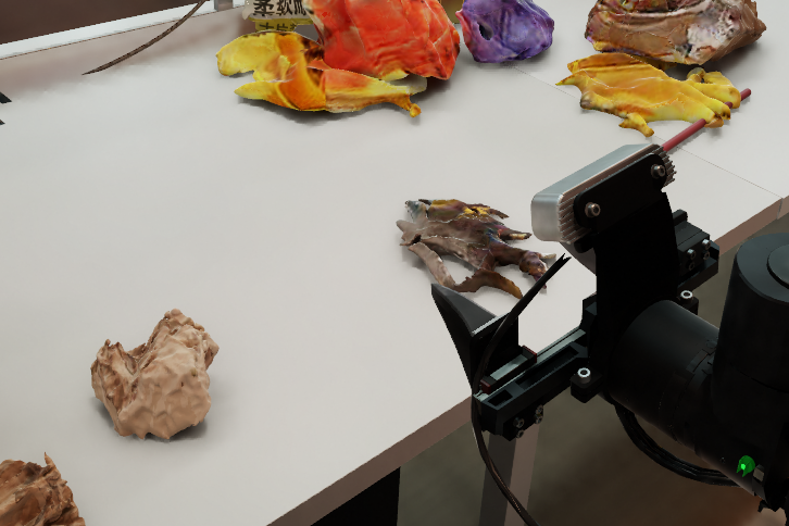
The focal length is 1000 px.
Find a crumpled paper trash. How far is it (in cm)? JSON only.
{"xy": [142, 384], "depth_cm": 62.0}
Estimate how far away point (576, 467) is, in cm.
163.6
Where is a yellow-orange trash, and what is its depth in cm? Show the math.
Pixel: (280, 78)
Opposite edges: (217, 52), (409, 97)
Size in pixels = sqrt((409 - 217)^2 + (97 - 52)^2) = 197 px
Real size ≈ 22.0 cm
Distance from the camera = focal length * real size / size in pixels = 1000 * 22.0 / 197 = 111.7 cm
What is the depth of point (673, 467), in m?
0.504
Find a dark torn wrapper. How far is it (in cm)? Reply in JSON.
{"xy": [470, 226], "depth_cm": 84.7}
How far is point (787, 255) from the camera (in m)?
0.419
